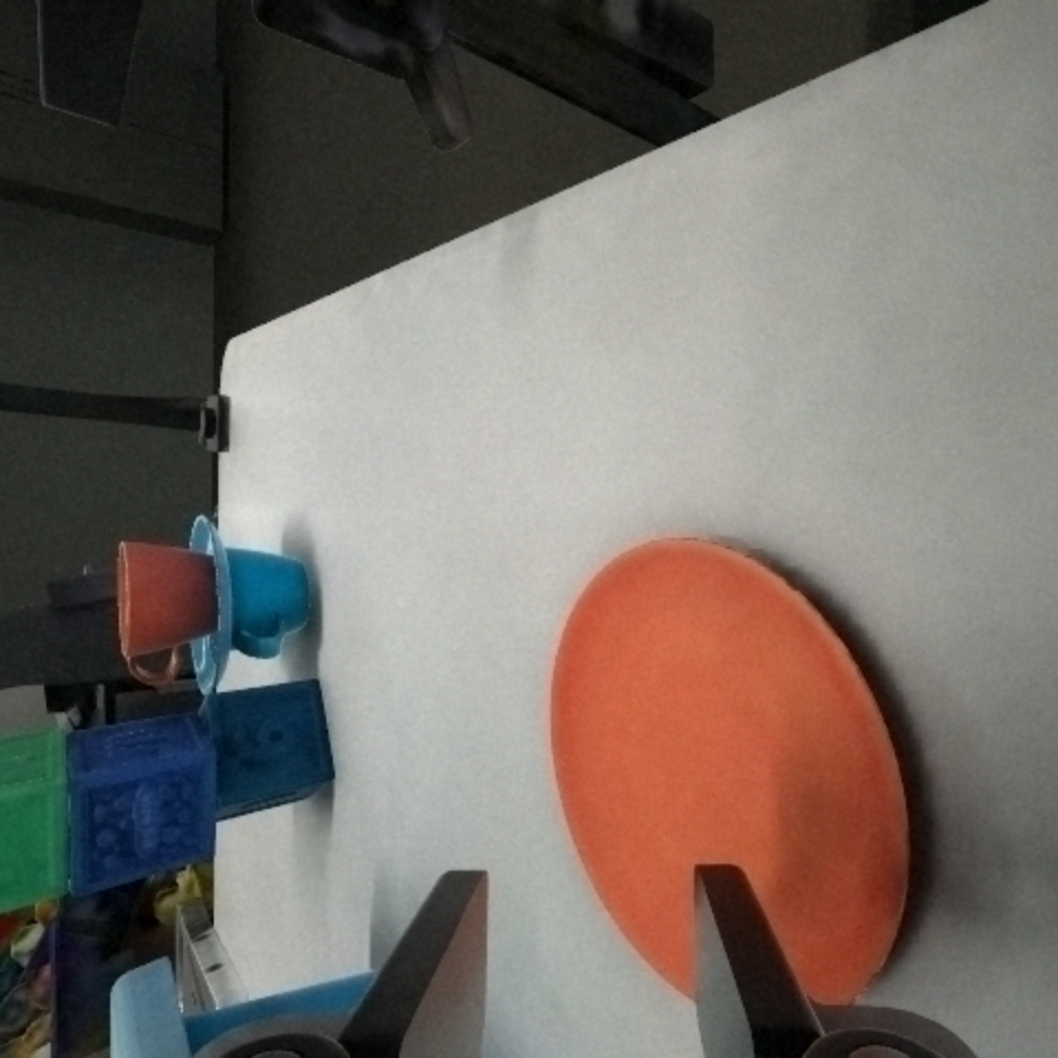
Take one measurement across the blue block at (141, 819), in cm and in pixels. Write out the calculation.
True size ≈ 7.3 cm
Opposite edges: (139, 720), (143, 877)
Apparent size = √((143 − 139)² + (877 − 720)²) = 157 px
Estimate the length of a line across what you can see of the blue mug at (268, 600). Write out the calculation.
True size ≈ 6.0 cm
Opposite edges: (266, 553), (271, 658)
Apparent size = √((271 − 266)² + (658 − 553)²) = 105 px
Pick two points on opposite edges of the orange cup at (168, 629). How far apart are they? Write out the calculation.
True size ≈ 7.4 cm
Opposite edges: (168, 546), (168, 682)
Apparent size = 682 − 546 = 136 px
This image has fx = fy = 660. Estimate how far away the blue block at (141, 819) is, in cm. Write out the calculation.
Distance = focal length × true size ÷ apparent size = 660 × 7.3 ÷ 157 = 30.7 cm
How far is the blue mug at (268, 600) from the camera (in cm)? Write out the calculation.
Distance = focal length × true size ÷ apparent size = 660 × 6.0 ÷ 105 = 37.7 cm
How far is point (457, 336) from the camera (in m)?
0.24
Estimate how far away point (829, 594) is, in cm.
12.5
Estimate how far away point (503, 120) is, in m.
1.61
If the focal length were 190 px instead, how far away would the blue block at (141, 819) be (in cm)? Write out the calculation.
Distance = focal length × true size ÷ apparent size = 190 × 7.3 ÷ 157 = 8.8 cm
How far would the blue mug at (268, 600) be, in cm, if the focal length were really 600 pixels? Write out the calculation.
Distance = focal length × true size ÷ apparent size = 600 × 6.0 ÷ 105 = 34.3 cm
